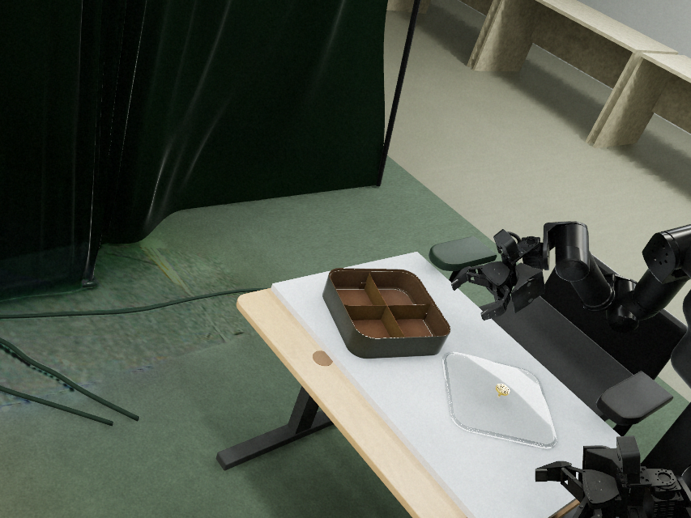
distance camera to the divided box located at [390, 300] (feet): 5.8
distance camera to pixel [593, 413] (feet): 5.4
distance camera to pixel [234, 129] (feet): 9.2
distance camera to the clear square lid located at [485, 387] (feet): 5.3
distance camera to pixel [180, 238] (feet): 9.0
